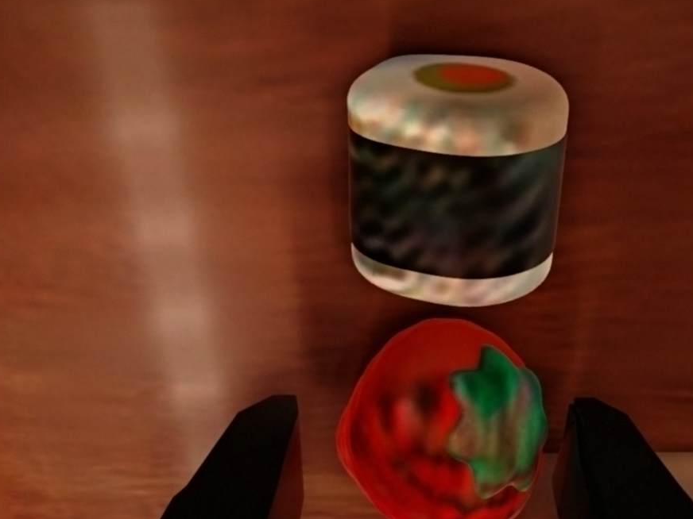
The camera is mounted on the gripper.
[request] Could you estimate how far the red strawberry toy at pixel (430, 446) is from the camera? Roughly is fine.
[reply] roughly 0.13 metres
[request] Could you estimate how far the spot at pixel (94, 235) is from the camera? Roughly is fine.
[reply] roughly 0.16 metres
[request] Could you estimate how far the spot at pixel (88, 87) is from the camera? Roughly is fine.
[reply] roughly 0.14 metres
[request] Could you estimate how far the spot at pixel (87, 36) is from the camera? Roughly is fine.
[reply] roughly 0.13 metres
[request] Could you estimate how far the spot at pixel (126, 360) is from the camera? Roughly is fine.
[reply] roughly 0.17 metres
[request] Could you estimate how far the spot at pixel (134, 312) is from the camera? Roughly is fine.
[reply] roughly 0.16 metres
